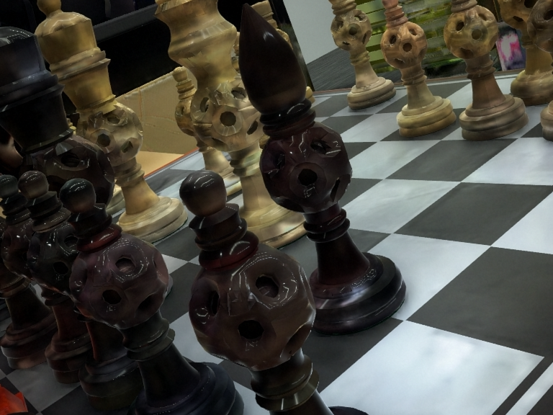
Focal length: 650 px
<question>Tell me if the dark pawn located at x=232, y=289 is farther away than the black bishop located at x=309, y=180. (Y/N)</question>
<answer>N.</answer>
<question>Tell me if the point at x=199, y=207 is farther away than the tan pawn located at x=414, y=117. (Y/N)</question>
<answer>N.</answer>
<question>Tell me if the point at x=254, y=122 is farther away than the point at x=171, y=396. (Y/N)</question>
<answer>Y.</answer>
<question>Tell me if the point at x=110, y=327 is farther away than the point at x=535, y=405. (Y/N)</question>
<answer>Y.</answer>
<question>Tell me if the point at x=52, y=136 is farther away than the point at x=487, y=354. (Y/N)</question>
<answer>Y.</answer>
